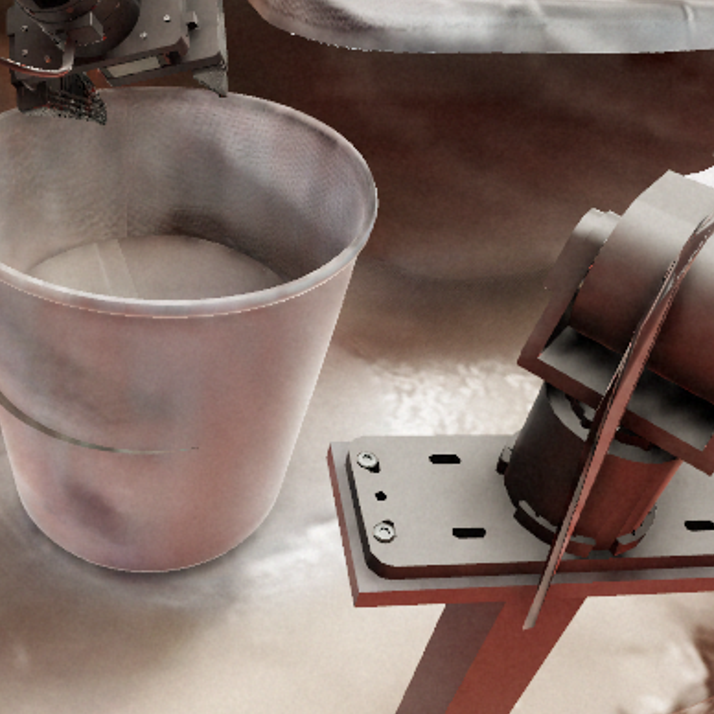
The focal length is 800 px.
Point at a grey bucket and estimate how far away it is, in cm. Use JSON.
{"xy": [234, 251], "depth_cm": 74.2}
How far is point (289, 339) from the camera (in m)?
0.53
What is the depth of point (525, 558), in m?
0.33
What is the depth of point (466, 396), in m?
0.88
